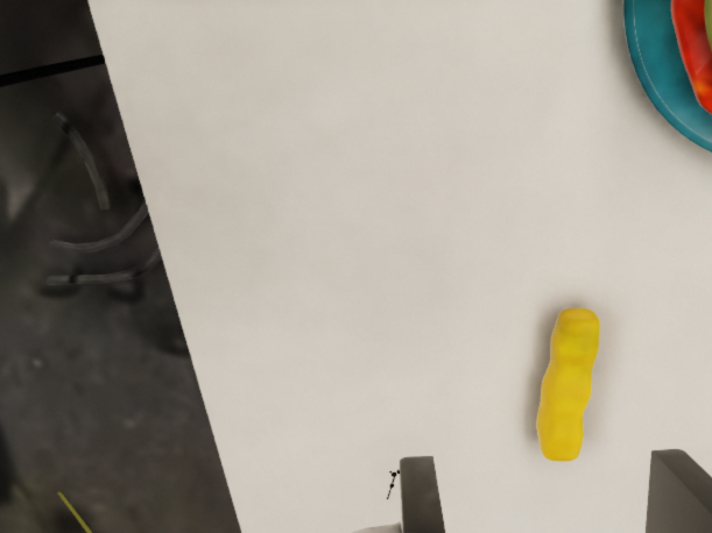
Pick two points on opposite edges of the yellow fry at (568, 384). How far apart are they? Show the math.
True span ≈ 1.5 cm
Edge pixels: (543, 380), (591, 388)
Span in pixels = √((591 − 543)² + (388 − 380)²) = 49 px
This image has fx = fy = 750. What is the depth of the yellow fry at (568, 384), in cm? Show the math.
Distance = focal length × true span ÷ span in pixels = 750 × 1.5 ÷ 49 = 23.0 cm
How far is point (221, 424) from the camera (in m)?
0.26
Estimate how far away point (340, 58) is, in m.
0.20
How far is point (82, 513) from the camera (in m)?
1.30
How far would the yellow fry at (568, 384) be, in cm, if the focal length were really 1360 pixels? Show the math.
Distance = focal length × true span ÷ span in pixels = 1360 × 1.5 ÷ 49 = 41.6 cm
